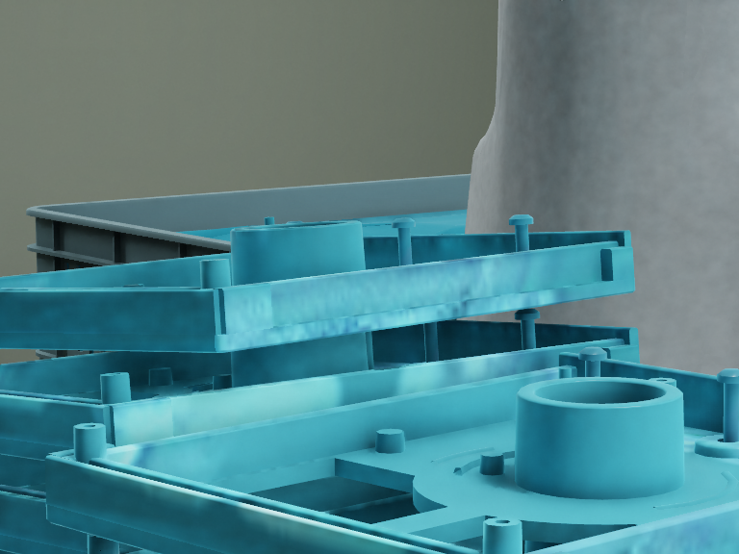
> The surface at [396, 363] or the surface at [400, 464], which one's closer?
surface at [400, 464]
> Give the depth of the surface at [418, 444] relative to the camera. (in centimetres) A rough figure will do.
42
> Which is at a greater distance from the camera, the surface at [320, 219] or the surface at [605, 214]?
surface at [320, 219]
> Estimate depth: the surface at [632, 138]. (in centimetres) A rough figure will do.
82
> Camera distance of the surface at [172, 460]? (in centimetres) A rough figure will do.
39
